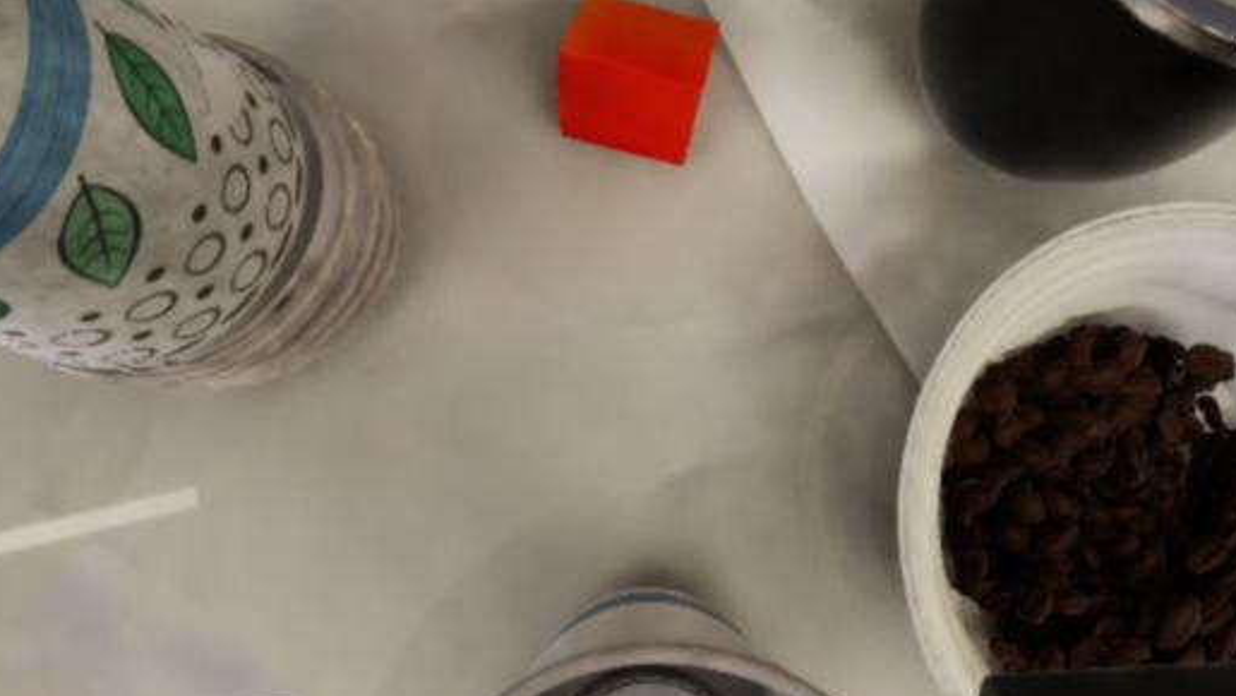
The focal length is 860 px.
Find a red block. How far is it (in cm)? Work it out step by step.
Position in the image: (620, 73)
Edge pixels: (556, 58), (700, 94)
Size in pixels = √((700 - 556)² + (94 - 58)²) = 148 px
Physical size ≈ 4.0 cm
Depth = focal length · physical size / size in pixels = 860 · 4.0 / 148 = 23.2 cm
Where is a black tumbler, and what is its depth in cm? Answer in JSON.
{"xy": [1150, 85], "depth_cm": 17.7}
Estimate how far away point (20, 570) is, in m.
0.240
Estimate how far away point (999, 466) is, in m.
0.226
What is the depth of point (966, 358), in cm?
20.4
